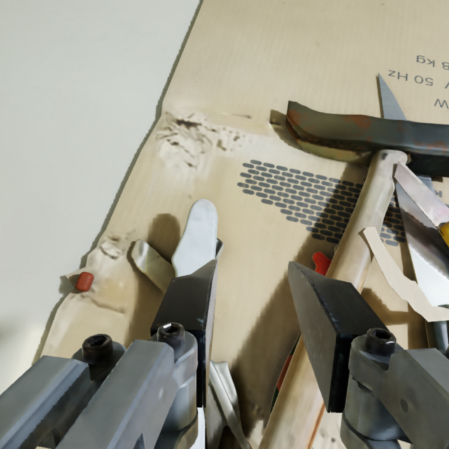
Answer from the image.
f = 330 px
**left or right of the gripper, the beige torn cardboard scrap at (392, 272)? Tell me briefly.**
From what I can see, right.

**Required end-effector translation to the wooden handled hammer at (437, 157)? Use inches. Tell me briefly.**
Shift 7.0 inches right, 1.2 inches up and 7.4 inches forward.

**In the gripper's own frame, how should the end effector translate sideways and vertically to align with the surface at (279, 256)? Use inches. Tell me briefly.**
Move 1.3 inches right and 2.1 inches down.

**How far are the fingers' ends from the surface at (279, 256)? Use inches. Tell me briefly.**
Approximately 6.6 inches.

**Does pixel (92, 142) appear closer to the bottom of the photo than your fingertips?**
No.

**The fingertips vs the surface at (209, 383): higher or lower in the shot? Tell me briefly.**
In the shot, the fingertips appear higher than the surface at (209, 383).

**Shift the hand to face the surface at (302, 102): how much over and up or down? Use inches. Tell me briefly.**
The move is 2.6 inches right and 3.3 inches up.

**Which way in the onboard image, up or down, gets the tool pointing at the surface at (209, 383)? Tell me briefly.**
Down.

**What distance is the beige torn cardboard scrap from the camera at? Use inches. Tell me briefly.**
10.0 inches.

